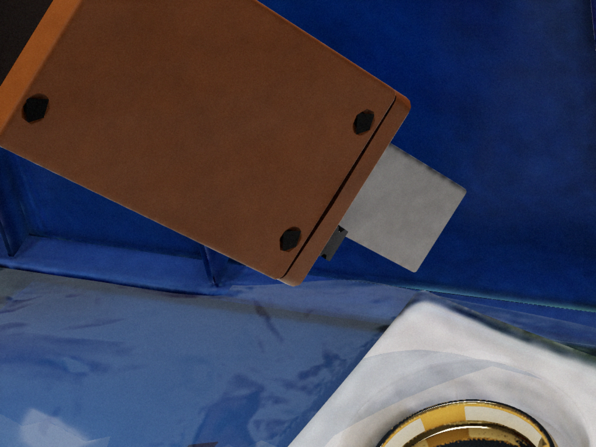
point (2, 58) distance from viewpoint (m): 0.351
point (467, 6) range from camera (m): 0.667
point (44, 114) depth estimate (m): 0.350
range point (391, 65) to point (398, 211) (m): 0.215
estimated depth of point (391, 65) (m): 0.696
